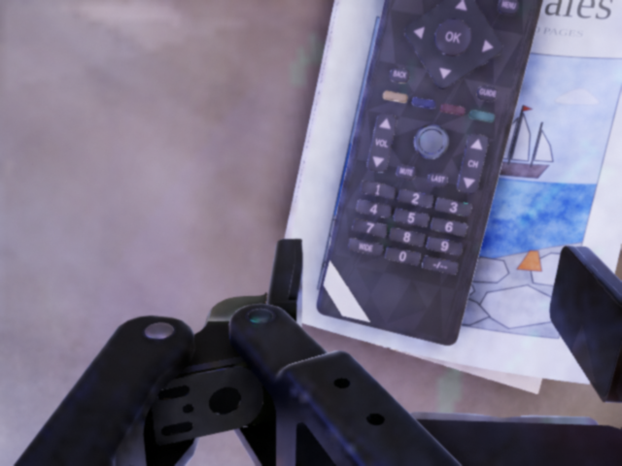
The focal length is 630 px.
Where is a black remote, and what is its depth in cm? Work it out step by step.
Location: (397, 249)
Endpoints: (352, 137), (499, 174)
Span in the image = √((499 − 352)² + (174 − 137)²) = 152 px
True span ≈ 5.5 cm
Depth = focal length × true span / span in the image = 630 × 5.5 / 152 = 22.8 cm
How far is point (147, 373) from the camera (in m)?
0.10
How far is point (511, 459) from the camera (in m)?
0.09
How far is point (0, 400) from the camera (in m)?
0.28
